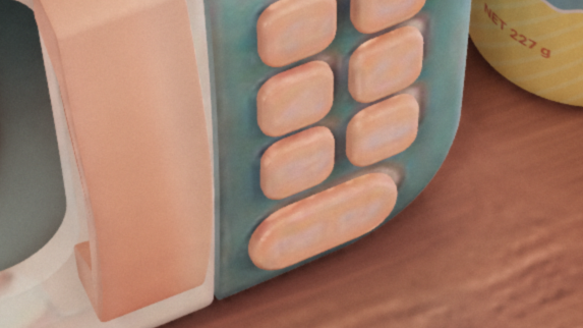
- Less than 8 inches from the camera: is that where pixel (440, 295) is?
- No
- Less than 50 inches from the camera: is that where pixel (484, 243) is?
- Yes
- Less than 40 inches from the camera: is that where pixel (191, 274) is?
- Yes
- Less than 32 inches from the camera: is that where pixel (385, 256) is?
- Yes
